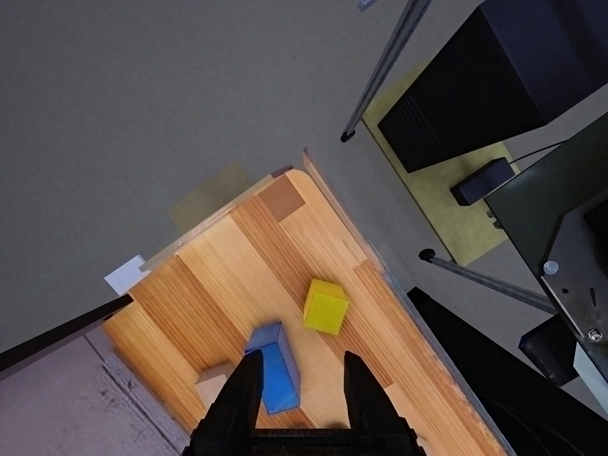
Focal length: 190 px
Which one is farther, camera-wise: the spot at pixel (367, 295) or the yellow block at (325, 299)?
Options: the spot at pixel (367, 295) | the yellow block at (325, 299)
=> the spot at pixel (367, 295)
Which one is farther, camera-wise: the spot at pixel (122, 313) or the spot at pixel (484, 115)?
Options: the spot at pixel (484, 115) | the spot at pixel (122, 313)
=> the spot at pixel (484, 115)
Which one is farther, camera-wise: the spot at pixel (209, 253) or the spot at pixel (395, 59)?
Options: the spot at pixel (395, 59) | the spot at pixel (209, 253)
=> the spot at pixel (395, 59)
